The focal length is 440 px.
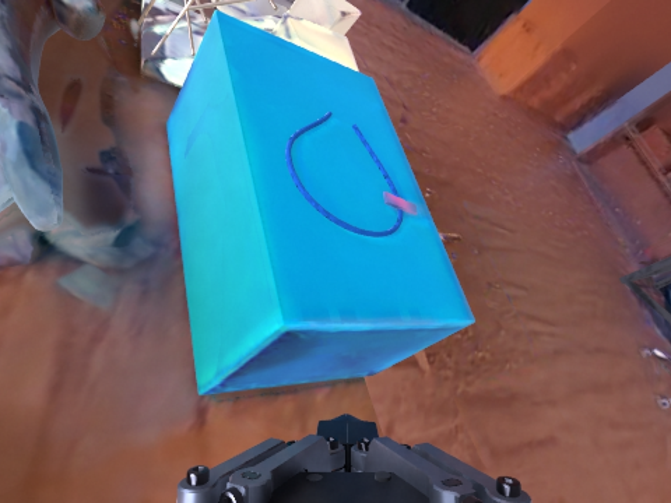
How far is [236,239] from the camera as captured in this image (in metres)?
0.357

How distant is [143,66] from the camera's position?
548 millimetres

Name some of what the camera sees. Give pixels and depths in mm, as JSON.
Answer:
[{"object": "blue cord", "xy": [404, 207], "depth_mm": 439}, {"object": "bright blue box", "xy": [248, 267], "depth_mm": 338}]

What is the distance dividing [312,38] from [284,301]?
375 millimetres

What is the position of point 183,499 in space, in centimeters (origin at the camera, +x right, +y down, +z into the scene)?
(-3.7, 6.0, 10.5)

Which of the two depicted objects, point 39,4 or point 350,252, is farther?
point 39,4

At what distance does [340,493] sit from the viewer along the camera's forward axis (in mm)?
119

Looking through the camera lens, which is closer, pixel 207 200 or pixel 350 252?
pixel 350 252

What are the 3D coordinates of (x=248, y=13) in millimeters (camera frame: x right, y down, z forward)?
(-150, -409, 746)

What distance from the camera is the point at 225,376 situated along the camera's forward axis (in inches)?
14.38

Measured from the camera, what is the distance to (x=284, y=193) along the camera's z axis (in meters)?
0.357

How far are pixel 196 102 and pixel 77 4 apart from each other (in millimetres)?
145

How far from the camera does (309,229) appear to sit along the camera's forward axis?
0.353 metres

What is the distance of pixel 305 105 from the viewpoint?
441mm

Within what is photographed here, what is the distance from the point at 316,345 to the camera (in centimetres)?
35.6

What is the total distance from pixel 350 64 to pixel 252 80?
0.193m

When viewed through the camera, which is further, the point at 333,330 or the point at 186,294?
the point at 186,294

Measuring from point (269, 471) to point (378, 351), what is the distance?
319 mm
